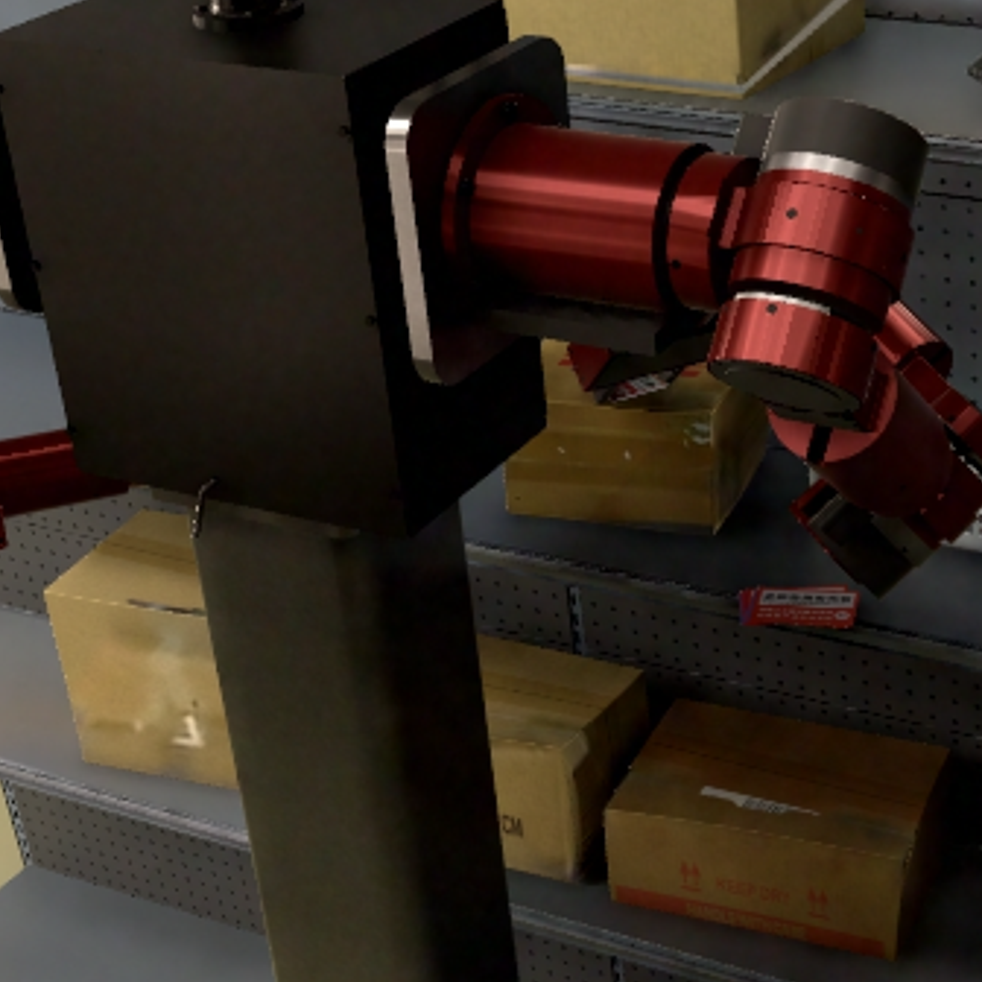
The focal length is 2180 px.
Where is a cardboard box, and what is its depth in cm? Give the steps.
Position in the image: (752, 860)
Edge pixels: (614, 793), (943, 859)
Span in the image = sqrt((943 - 614)^2 + (859 - 793)^2) = 336 px
Real span: about 34.3 cm
Depth = focal length * real span / span in the image = 2180 * 34.3 / 336 = 222.5 cm
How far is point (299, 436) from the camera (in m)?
1.439
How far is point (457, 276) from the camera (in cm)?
135.9
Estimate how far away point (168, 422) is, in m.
1.488
